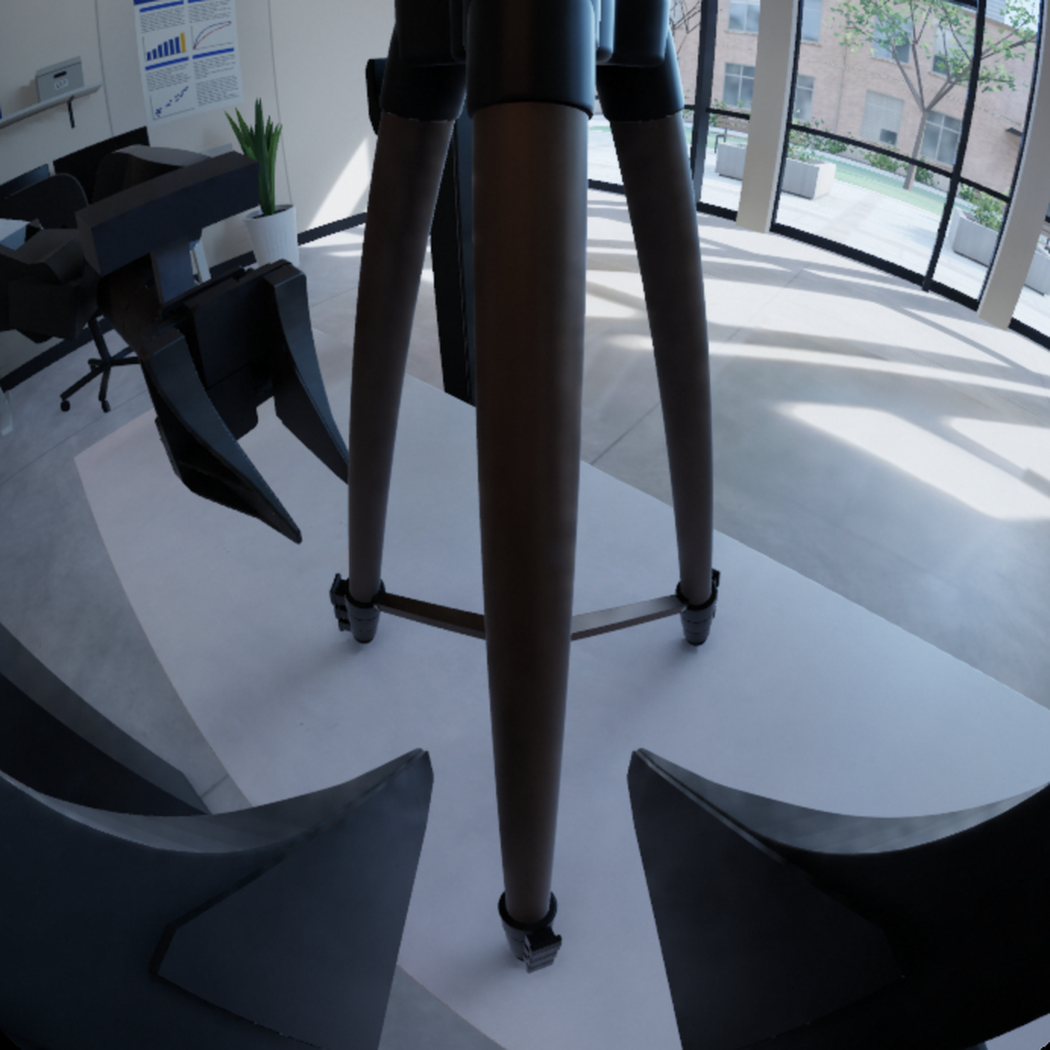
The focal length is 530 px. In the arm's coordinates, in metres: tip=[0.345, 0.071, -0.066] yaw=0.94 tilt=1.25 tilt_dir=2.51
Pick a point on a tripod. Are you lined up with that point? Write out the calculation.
Tripod: pixel (565, 41)
Spot straight below the gripper: (530, 791)
Gap right in the picture ≈ 0.005 m
Gap up in the picture ≈ 0.051 m
Picture right, in the arm's axes = (cos(yaw), sin(yaw)) = (cos(0.94), sin(0.94)) = (0.590, 0.808)
Picture up, in the arm's axes = (-sin(yaw), cos(yaw)) = (-0.808, 0.590)
Move = gap right × picture right + gap up × picture up = 0.005 × (0.590, 0.808) + 0.051 × (-0.808, 0.590) = (-0.038, 0.034) m
New position = tip + move = (0.345, 0.071) + (-0.038, 0.034) = (0.307, 0.105) m
Length of the move = √((-0.038)² + 0.034²) = 0.051 m
Lined up (within 0.02 m)? 0.051 ≥ 0.02, so no
